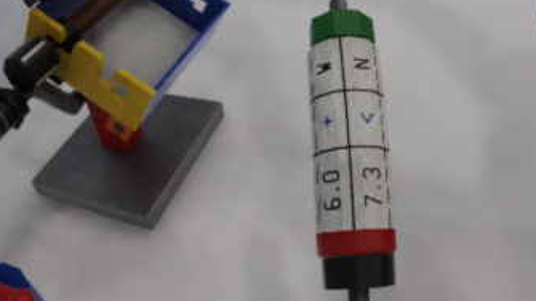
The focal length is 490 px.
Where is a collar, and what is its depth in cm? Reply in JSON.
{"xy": [320, 32], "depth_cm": 19.7}
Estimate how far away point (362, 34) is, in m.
0.19
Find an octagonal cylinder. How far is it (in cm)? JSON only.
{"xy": [348, 68], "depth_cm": 18.5}
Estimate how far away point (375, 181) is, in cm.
17.3
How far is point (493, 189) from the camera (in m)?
0.37
